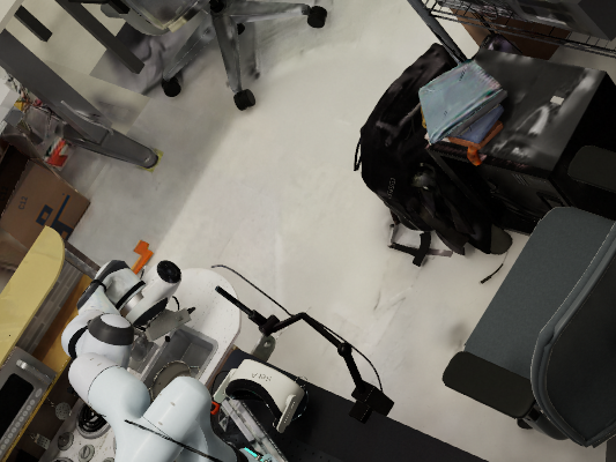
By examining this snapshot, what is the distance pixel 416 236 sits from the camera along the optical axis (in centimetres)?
460.0

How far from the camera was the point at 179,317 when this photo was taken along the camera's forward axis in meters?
3.982

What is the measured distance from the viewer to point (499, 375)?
335.9cm

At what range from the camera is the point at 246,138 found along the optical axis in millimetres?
5231

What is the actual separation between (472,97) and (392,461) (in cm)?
110.5

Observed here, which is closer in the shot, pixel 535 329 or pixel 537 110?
pixel 535 329

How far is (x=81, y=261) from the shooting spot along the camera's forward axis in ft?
13.254

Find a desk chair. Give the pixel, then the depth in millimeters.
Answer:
(220, 23), 5357 millimeters

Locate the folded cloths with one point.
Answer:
(442, 112)

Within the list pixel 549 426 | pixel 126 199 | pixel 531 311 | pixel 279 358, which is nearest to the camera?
pixel 549 426

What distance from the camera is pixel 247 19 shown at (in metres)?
5.345

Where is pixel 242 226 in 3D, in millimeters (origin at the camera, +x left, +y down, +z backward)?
(217, -13, -5024)

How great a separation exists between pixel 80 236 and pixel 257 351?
1.530 metres

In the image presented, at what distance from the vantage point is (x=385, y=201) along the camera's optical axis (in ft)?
14.747

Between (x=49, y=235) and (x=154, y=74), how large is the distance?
1851 millimetres

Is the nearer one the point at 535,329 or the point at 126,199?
the point at 535,329

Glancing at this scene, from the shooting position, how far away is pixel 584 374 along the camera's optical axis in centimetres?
327.3

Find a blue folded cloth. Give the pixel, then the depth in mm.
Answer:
[477,127], 3992 mm

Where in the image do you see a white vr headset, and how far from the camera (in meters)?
[280, 397], 3.435 meters

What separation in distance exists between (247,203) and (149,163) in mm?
505

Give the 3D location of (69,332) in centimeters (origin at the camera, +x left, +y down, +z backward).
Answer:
(54.5, 23.2, -350.2)

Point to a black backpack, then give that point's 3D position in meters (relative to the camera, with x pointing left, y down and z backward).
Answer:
[443,199], at (-0.379, -0.089, -4.278)
